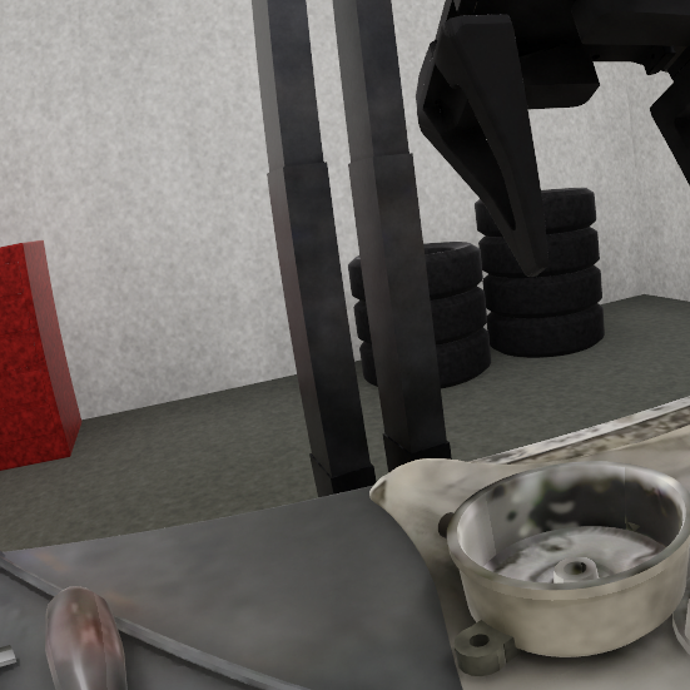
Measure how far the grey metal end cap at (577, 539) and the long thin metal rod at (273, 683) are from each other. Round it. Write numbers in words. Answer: ten centimetres
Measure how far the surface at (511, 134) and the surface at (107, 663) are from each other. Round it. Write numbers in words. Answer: nineteen centimetres
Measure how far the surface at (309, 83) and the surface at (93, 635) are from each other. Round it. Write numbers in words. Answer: fifty-four centimetres
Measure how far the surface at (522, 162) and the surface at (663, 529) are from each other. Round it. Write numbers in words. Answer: twelve centimetres
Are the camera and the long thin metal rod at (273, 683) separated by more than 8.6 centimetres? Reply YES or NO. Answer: YES
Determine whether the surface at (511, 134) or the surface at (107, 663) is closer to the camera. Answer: the surface at (107, 663)
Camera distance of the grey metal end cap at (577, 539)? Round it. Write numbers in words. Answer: nineteen centimetres
